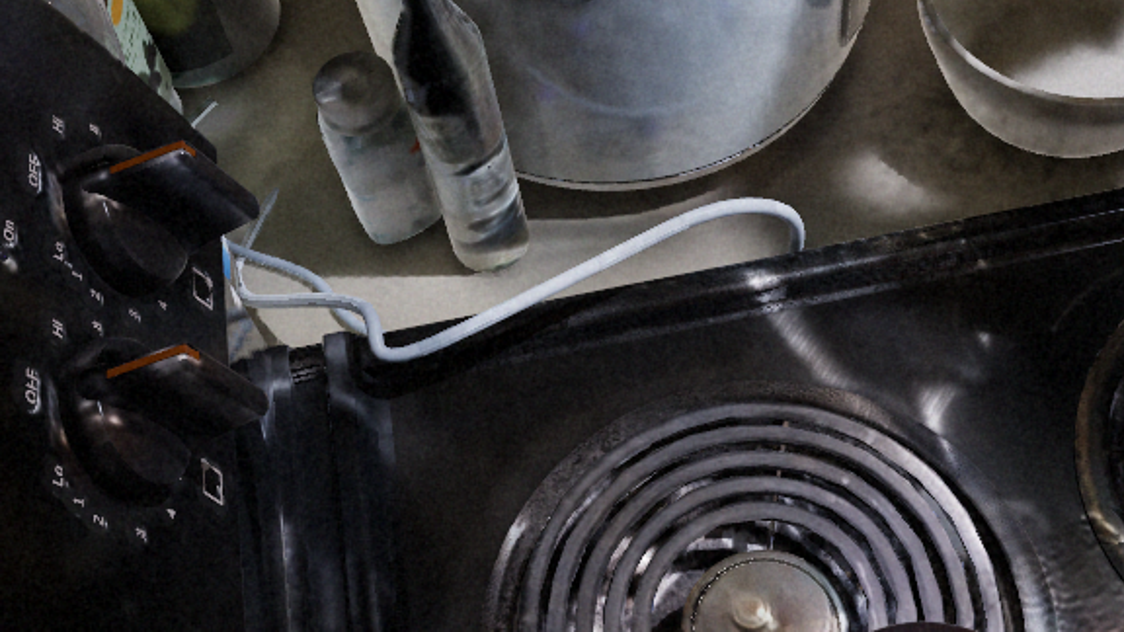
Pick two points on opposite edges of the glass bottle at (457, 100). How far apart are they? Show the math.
Actual size: about 3.7 cm
Endpoints: (410, 113), (495, 91)
Size in the image = sqrt((495 - 410)^2 + (113 - 91)^2) = 88 px
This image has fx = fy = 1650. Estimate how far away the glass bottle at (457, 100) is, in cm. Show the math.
Depth = focal length * actual size / size in the image = 1650 * 3.7 / 88 = 69.4 cm
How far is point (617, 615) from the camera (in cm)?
64.7
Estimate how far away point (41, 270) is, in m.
0.469
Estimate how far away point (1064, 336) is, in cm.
71.0
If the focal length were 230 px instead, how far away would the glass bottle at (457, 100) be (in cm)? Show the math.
Depth = focal length * actual size / size in the image = 230 * 3.7 / 88 = 9.7 cm
